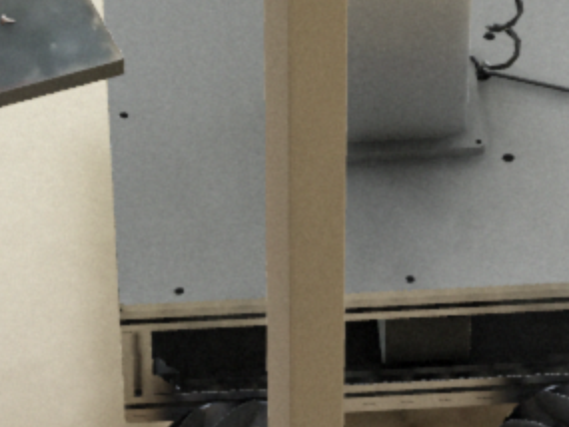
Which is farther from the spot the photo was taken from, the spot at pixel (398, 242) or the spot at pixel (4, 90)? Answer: The spot at pixel (398, 242)
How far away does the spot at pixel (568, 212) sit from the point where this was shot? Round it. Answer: Approximately 4.1 m
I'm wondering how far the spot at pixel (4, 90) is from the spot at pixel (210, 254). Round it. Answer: Approximately 0.6 m
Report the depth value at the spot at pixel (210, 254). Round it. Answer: Approximately 4.0 m
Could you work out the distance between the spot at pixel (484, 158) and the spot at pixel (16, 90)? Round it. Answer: Approximately 0.8 m
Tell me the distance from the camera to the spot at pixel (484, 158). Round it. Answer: Approximately 4.1 m
